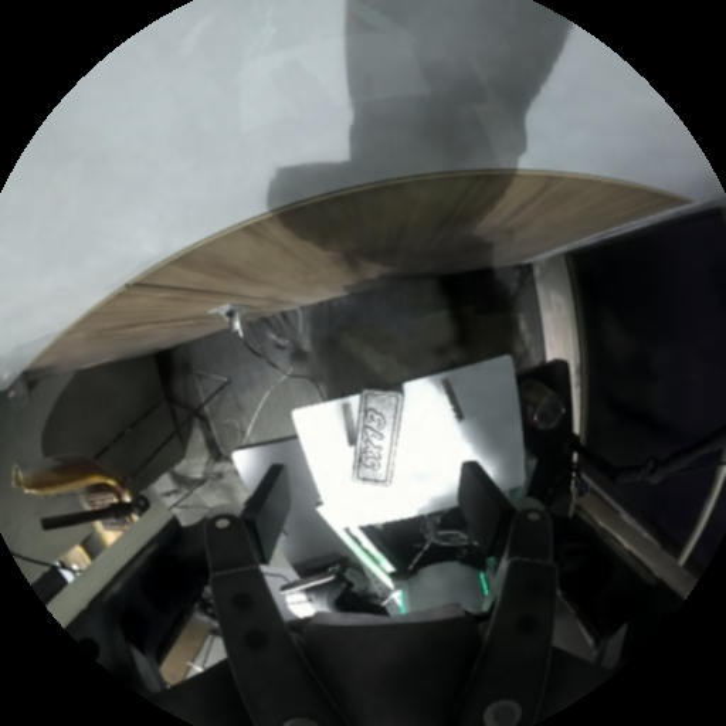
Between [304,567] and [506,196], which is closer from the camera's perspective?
[506,196]

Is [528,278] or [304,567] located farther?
[528,278]

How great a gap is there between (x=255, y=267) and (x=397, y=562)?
22.54 inches

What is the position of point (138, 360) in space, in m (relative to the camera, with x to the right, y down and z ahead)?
(-1.160, -0.011, 1.095)

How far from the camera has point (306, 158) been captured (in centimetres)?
15.6

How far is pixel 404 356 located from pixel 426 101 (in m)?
1.03

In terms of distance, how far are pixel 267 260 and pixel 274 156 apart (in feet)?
0.84

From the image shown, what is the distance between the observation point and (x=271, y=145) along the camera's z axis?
130 mm

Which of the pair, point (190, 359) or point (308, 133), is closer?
point (308, 133)

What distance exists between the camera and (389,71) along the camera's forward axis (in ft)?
0.27

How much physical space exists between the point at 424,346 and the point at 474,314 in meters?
0.25

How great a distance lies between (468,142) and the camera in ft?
0.52

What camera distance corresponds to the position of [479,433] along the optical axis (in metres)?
0.34

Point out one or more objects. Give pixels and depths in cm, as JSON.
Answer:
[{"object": "chair", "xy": [82, 468], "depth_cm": 40.8}, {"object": "grey rectangular slab", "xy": [372, 441], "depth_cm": 32.4}]

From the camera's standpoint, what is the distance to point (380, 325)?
111.2cm

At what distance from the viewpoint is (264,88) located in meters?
0.08

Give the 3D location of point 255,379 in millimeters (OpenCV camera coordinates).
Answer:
(-487, 74, 1191)

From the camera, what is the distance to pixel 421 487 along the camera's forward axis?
0.35m
